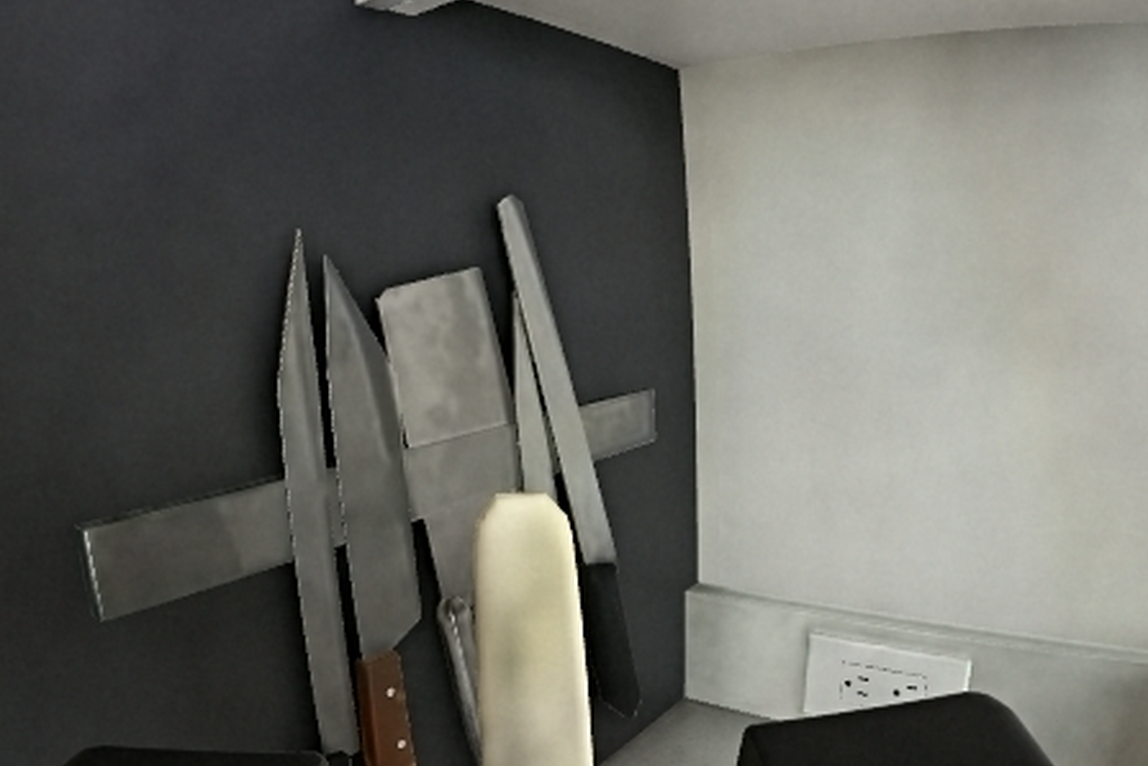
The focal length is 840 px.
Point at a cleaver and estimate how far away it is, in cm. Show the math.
Pixel: (435, 384)
Endpoints: (425, 280), (461, 433)
Size in the image = sqrt((461 - 425)**2 + (433 - 280)**2) = 157 px
True size ~ 8.3 cm
Depth = focal length * true size / size in the image = 840 * 8.3 / 157 = 44.4 cm
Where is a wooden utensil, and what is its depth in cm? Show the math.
Pixel: (514, 625)
Endpoints: (478, 684), (587, 677)
Size in the image = sqrt((587 - 478)**2 + (684 - 677)**2) = 109 px
True size ~ 1.9 cm
Depth = focal length * true size / size in the image = 840 * 1.9 / 109 = 14.6 cm
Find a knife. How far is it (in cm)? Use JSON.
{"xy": [620, 664], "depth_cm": 57.5}
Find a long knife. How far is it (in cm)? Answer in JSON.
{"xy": [301, 505], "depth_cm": 36.2}
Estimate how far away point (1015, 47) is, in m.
0.46
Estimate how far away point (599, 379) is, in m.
0.56
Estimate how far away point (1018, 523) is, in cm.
51.7
